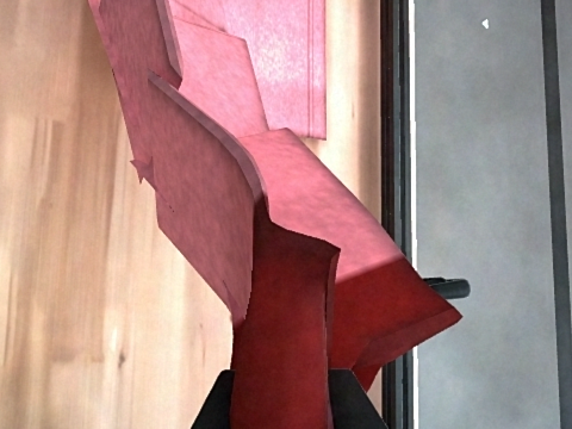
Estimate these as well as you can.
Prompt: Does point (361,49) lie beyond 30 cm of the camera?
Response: yes

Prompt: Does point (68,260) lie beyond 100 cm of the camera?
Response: no

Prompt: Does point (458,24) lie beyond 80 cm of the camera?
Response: yes

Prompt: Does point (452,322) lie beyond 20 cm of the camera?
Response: no

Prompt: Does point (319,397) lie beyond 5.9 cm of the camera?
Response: yes

